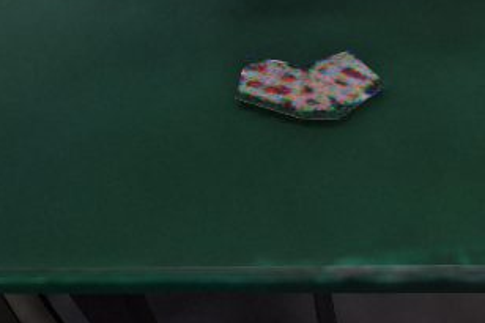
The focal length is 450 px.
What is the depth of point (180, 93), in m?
0.143
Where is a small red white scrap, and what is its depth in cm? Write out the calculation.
Location: (328, 79)
Edge pixels: (236, 91), (385, 82)
Size in pixels = √((385 - 236)² + (91 - 82)²) = 149 px
Actual size ≈ 4.5 cm
Distance from the camera = focal length · actual size / size in pixels = 450 · 4.5 / 149 = 13.6 cm
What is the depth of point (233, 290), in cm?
10.1
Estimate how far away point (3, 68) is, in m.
0.161
